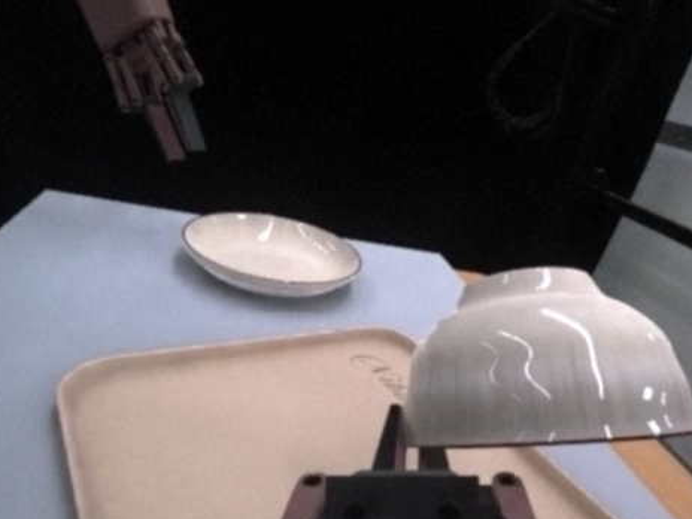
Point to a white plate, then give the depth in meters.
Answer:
(231, 239), 0.577 meters

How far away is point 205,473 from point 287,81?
1.257 metres

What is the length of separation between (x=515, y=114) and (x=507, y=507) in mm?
1579

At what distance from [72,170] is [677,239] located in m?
1.550

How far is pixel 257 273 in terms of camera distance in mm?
509

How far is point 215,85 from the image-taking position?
136.7cm

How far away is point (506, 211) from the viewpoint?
64.54 inches

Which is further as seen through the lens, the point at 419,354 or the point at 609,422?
the point at 419,354

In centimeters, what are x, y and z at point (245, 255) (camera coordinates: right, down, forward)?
(-10.3, -0.1, 54.5)

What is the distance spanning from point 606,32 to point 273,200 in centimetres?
111.9

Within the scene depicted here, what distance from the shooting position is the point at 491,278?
0.187 m

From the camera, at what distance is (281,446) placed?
298 millimetres

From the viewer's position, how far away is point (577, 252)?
153.3cm

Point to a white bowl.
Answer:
[555,357]

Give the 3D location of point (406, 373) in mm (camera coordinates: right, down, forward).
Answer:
(53, 98, 400)

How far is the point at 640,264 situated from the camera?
1.530m

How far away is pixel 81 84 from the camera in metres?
1.310

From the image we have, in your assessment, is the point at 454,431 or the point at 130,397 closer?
the point at 454,431

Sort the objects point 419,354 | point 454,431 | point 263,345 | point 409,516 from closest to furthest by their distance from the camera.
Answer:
point 409,516 < point 454,431 < point 419,354 < point 263,345
